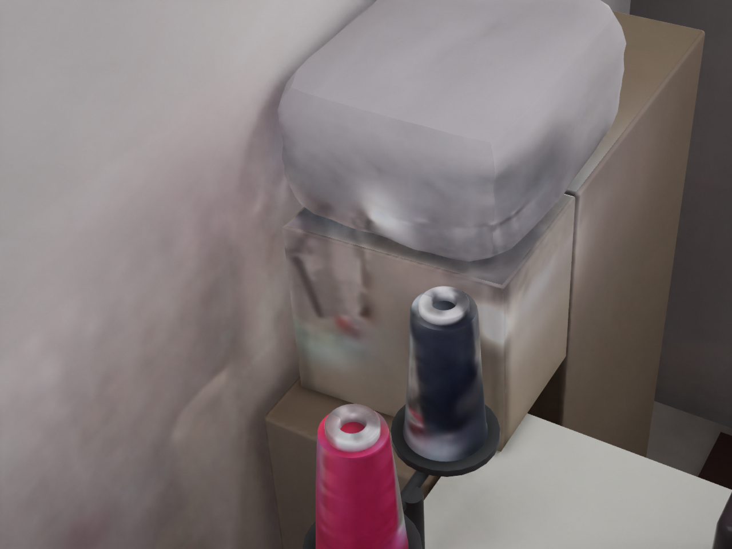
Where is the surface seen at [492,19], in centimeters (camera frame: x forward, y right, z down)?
(97.6, 9.9, -20.0)

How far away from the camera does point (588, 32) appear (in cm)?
95.9

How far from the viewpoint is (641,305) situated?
1.302m

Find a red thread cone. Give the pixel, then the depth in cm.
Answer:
(350, 446), 73.9 cm

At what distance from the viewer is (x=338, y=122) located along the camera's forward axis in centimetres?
89.9

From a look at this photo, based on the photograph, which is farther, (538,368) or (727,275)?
(727,275)

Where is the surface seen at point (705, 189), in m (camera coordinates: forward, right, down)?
(1.813, 0.496, -0.125)

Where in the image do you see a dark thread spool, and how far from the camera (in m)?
[454,430], 0.866 m

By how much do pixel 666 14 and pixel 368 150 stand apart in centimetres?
92.9

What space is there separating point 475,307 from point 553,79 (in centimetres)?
19.6

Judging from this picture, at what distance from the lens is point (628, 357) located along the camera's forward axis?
4.332 feet

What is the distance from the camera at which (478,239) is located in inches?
35.39

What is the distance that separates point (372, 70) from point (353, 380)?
279 millimetres

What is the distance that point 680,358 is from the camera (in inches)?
79.75

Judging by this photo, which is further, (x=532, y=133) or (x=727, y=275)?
(x=727, y=275)

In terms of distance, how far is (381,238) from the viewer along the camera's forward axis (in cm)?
96.8

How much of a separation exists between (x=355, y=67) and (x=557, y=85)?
0.150 metres

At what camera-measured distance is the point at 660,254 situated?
1.311m
